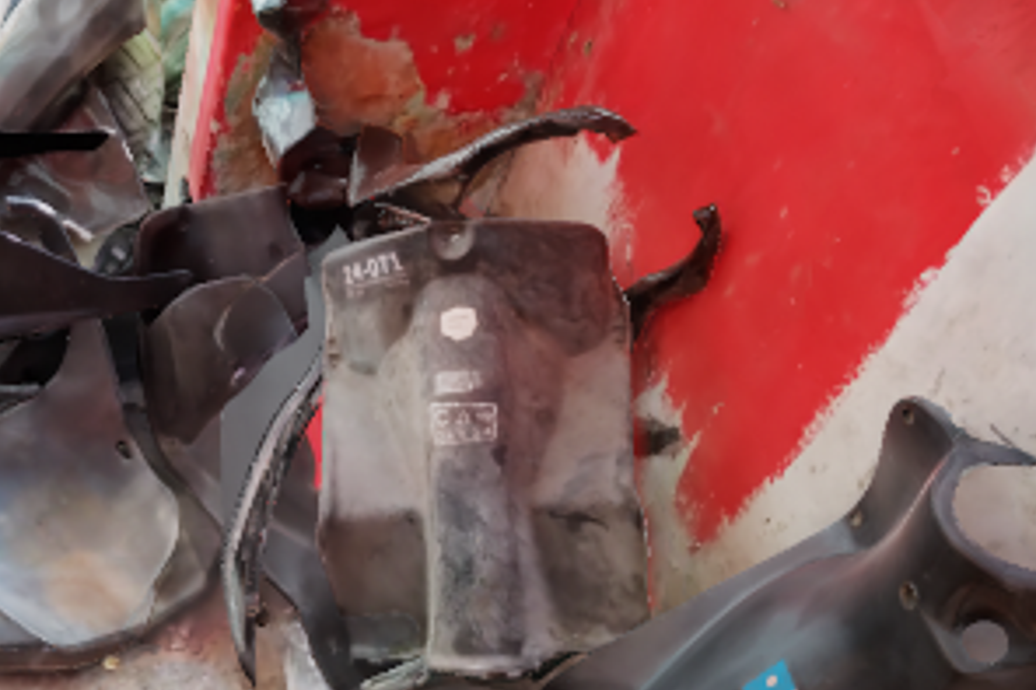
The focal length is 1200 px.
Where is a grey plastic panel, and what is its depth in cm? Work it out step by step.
Location: (533, 422)
Endpoints: (456, 221), (492, 678)
Apparent size = sqrt((492 - 456)**2 + (678 - 221)**2) = 458 px
Actual size ~ 42.3 cm
Distance from the camera = focal length * actual size / apparent size = 1200 * 42.3 / 458 = 110.8 cm
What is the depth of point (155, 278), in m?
1.254
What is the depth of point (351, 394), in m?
1.219
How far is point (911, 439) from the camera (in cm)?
88.7
